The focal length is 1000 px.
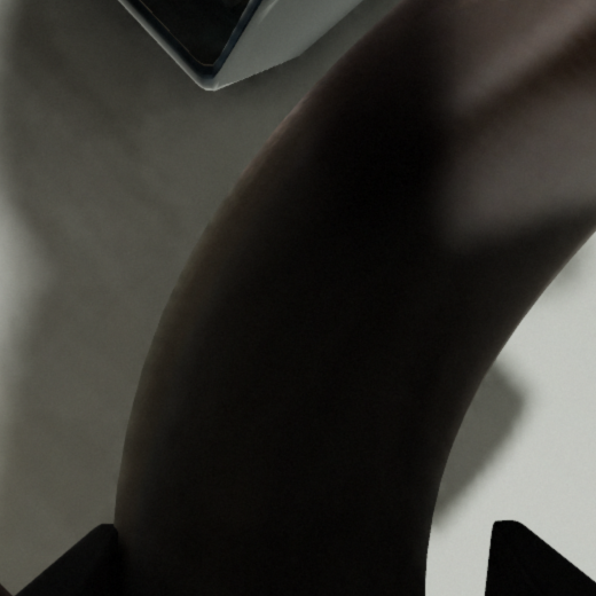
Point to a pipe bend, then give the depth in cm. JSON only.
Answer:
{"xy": [562, 103], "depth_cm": 10.7}

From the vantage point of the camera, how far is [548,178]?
107 millimetres

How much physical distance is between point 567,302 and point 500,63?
5.78 inches

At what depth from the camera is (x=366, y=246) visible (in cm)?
10.2

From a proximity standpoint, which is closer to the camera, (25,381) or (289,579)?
(289,579)

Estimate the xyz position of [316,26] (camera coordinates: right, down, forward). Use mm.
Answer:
(4, -63, 234)

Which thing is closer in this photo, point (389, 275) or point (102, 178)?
point (389, 275)

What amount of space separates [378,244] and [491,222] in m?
0.013

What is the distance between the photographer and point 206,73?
0.670 feet

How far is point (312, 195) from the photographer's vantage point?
0.346 ft

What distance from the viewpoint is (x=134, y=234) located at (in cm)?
23.8

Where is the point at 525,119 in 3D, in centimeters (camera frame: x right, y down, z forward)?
(2.4, -1.9, 10.6)

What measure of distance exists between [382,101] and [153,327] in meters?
0.138

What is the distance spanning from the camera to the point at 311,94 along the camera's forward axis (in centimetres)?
11.8

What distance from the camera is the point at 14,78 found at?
241mm

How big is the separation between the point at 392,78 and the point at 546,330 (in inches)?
5.77

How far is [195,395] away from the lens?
0.102 m
